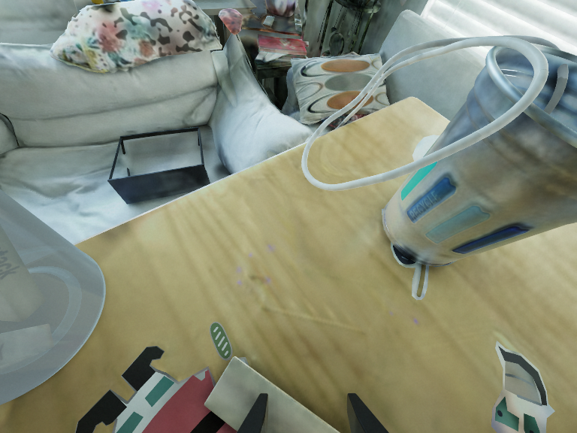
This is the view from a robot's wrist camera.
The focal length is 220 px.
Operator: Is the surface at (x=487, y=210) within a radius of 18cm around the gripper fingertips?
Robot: Yes.
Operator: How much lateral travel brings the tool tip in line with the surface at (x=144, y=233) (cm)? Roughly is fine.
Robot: 12cm left.
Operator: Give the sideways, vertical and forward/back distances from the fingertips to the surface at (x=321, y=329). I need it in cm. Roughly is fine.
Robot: 1cm right, 1cm up, 4cm forward.
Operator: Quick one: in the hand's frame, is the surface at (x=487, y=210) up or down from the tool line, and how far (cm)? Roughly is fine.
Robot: 10cm up.
